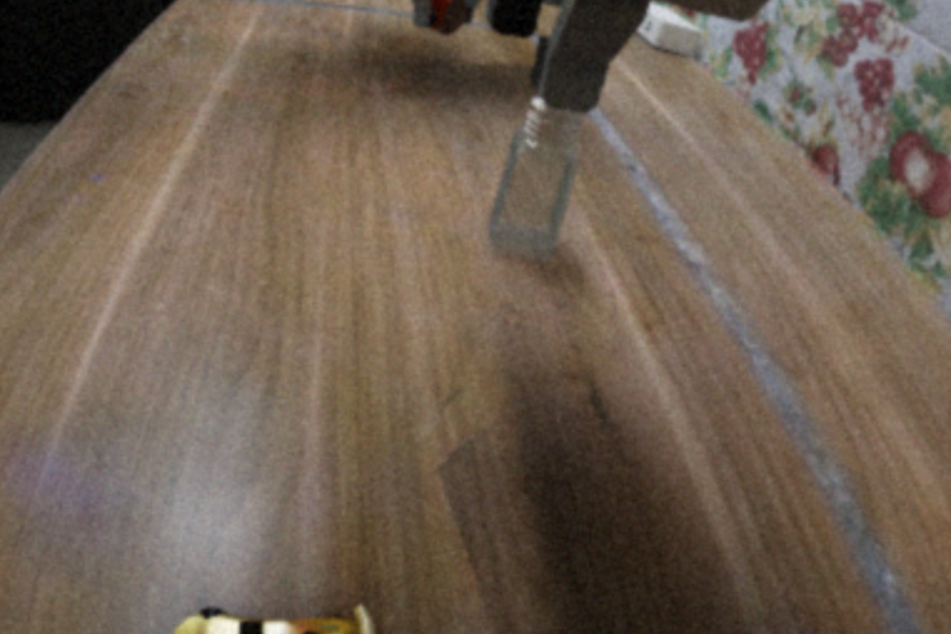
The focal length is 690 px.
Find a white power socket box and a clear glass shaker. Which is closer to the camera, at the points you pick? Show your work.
White power socket box: at (680, 36), depth ≈ 90.7 cm
Clear glass shaker: at (532, 175), depth ≈ 37.8 cm
Comparison: 37.8 < 90.7
Closer: clear glass shaker
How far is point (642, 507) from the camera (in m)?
0.28
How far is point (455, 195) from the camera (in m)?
0.46
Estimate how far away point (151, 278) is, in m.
0.34
